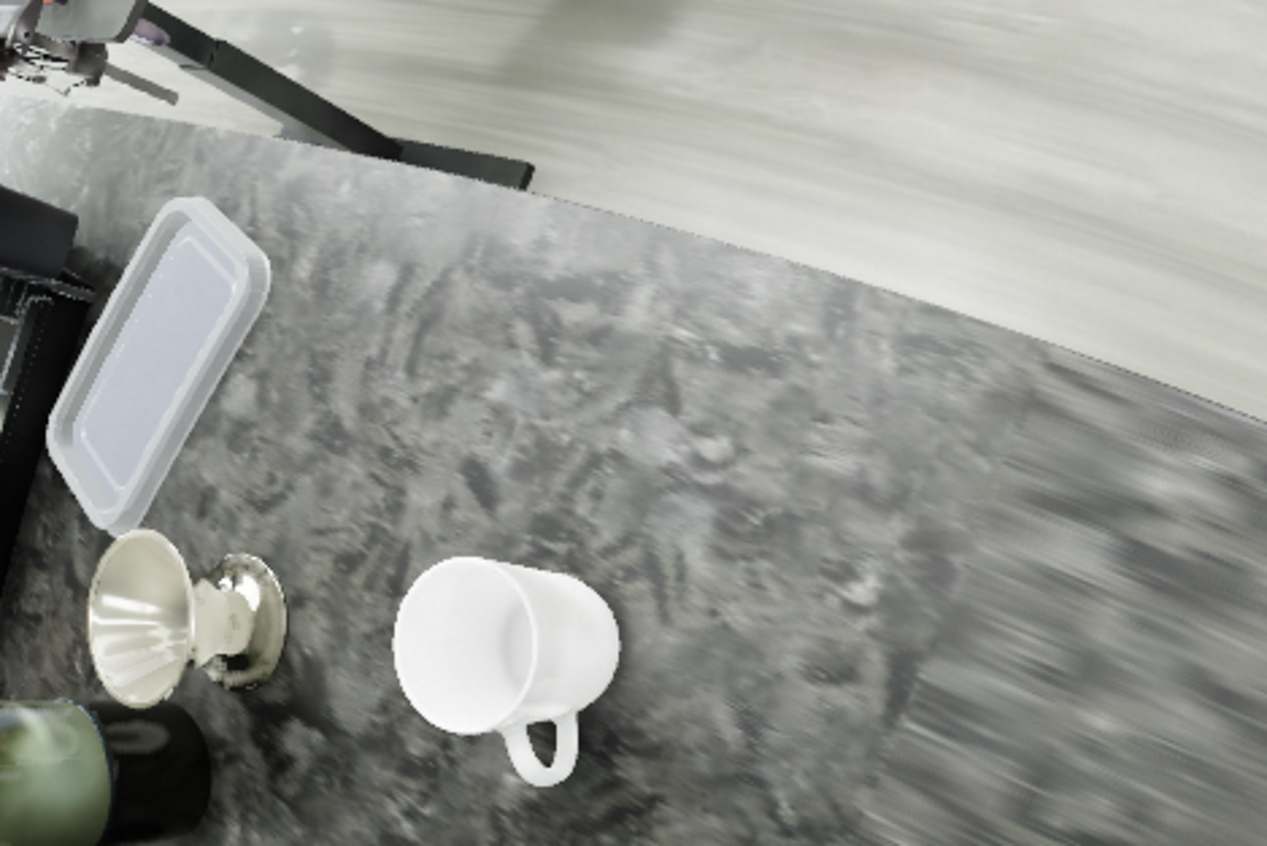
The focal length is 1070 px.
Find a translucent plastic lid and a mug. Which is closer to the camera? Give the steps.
Translucent plastic lid: at (201, 312), depth ≈ 69.6 cm
Mug: at (495, 617), depth ≈ 54.4 cm
Comparison: 54.4 < 69.6
Closer: mug
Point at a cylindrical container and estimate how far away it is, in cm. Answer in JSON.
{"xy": [101, 795], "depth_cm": 56.7}
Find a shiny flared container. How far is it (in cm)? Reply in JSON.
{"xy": [136, 609], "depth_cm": 61.2}
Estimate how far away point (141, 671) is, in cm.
59.8
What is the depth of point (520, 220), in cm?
58.4
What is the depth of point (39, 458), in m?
0.77
